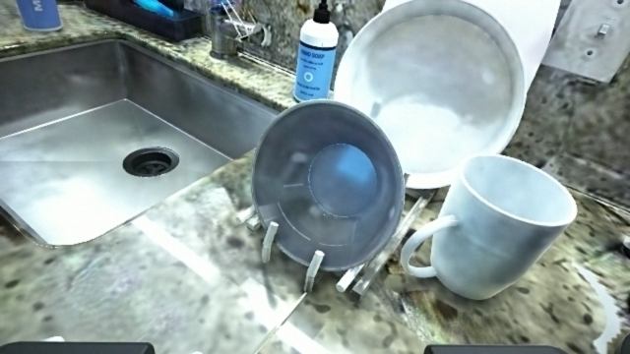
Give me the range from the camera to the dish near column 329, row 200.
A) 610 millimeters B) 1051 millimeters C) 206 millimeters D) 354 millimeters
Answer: D)
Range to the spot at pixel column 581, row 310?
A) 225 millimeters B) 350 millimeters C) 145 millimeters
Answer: B)
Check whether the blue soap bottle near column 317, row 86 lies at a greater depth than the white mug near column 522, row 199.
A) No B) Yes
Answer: B)
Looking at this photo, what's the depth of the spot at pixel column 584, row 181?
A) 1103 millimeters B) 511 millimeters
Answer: B)
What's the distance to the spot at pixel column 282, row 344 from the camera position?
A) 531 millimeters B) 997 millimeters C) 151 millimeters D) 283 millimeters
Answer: D)
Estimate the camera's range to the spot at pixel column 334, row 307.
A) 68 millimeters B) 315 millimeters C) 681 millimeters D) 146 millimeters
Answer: B)
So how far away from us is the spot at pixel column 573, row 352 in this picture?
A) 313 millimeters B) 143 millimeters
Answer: A)
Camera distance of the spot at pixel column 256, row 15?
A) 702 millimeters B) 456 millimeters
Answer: A)
